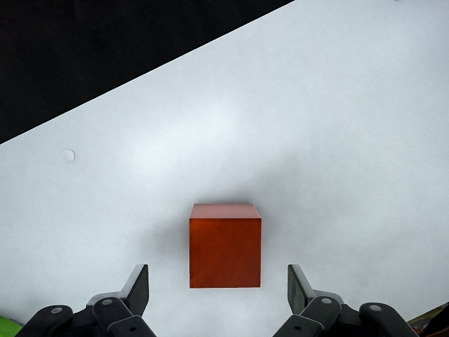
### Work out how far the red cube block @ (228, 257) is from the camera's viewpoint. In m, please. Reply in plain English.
Roughly 0.232 meters from the viewpoint.

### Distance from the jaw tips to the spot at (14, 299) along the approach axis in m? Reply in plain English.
0.080 meters forward.

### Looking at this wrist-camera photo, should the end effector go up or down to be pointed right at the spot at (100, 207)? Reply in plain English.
The answer is up.

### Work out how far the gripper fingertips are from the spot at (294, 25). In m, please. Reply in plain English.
I estimate 0.204 meters.

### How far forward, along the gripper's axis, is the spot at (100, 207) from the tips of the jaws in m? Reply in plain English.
Something like 0.086 meters.

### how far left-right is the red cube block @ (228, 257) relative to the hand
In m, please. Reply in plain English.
0.006 meters right, more or less.

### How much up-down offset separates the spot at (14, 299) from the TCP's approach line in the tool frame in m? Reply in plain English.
About 0.059 meters down.

